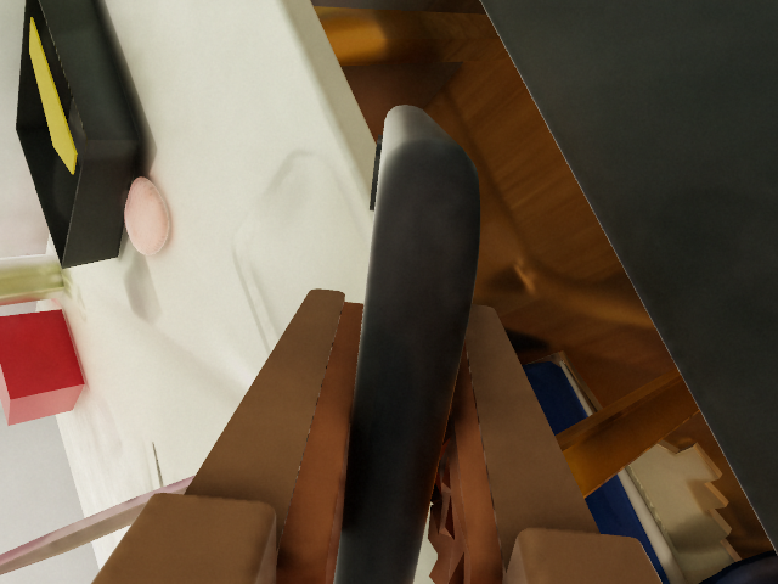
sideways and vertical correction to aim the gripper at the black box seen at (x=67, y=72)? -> Left 7.7 in / up 0.7 in.
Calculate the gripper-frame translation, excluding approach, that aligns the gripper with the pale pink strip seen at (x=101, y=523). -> Left 3.9 in / down 4.3 in.
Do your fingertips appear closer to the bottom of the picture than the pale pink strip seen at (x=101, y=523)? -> No.
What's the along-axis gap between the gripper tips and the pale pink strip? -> ~2.5 in.
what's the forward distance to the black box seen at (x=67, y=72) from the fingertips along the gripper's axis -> ~10.3 in.
